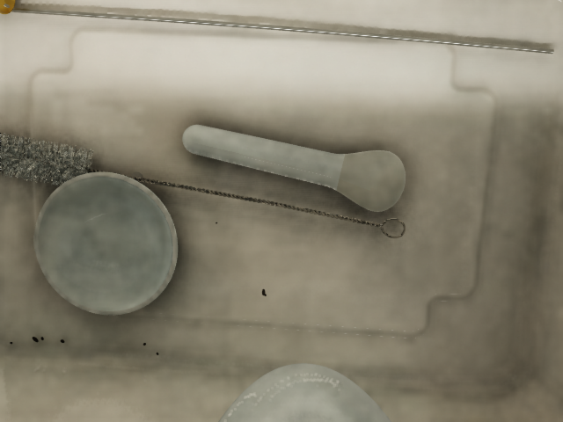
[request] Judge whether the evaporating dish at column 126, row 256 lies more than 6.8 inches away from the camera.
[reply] Yep
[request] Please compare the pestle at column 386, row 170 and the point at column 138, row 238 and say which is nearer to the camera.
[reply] The pestle at column 386, row 170
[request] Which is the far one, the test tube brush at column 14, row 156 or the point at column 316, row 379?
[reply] The test tube brush at column 14, row 156
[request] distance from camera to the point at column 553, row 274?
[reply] About 9.1 inches
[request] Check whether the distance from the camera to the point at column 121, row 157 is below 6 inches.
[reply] Nope
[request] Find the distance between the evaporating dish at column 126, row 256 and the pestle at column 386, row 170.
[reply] About 5.1 inches
